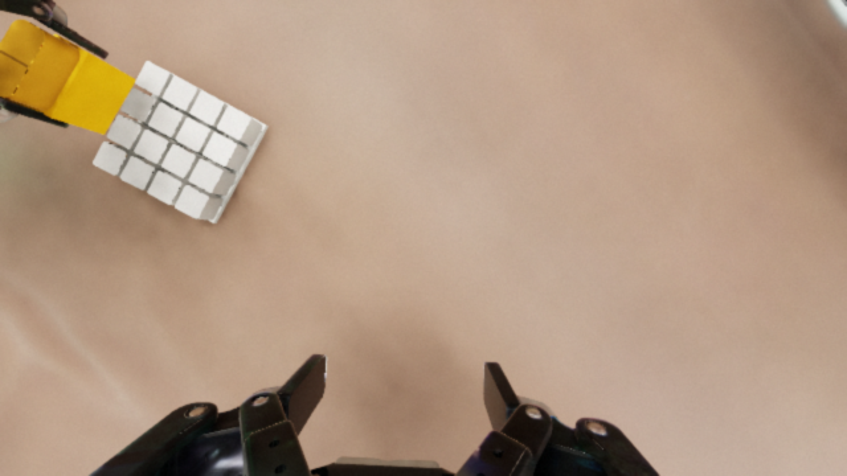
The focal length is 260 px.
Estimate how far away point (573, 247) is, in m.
0.305
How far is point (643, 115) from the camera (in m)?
0.303
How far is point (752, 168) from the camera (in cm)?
30.7
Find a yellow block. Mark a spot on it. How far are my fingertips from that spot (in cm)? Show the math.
Where the fingertips would meet: pixel (409, 366), depth ≈ 14.8 cm
Yellow block: pixel (89, 89), depth ≈ 22.2 cm
Ahead = object depth - fingertip depth = 22.2 - 14.8 = 7.4 cm
Right of the fingertips ≈ -28.2 cm
Down from the fingertips ≈ -20.4 cm
Distance = sqrt(ahead^2 + right^2 + down^2) = sqrt(7.4^2 + (-28.2)^2 + (-20.4)^2) = 35.6 cm
